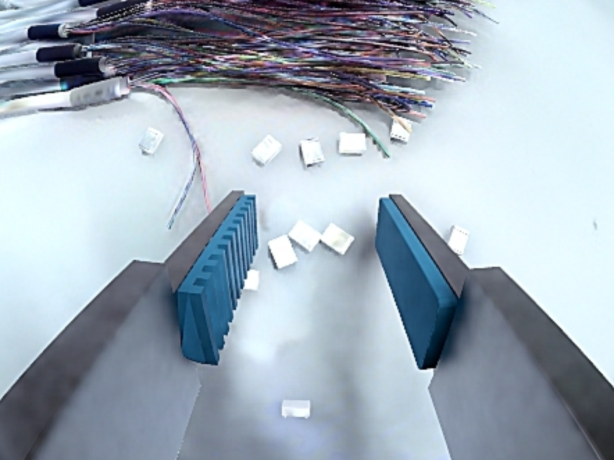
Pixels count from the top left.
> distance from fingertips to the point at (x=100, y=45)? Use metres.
About 0.120 metres.
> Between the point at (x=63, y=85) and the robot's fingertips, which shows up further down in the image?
The robot's fingertips.
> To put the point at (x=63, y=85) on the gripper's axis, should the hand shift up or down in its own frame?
Up.
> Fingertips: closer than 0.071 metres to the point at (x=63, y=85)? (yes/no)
No.
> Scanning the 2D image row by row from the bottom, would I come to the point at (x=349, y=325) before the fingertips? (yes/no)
Yes.
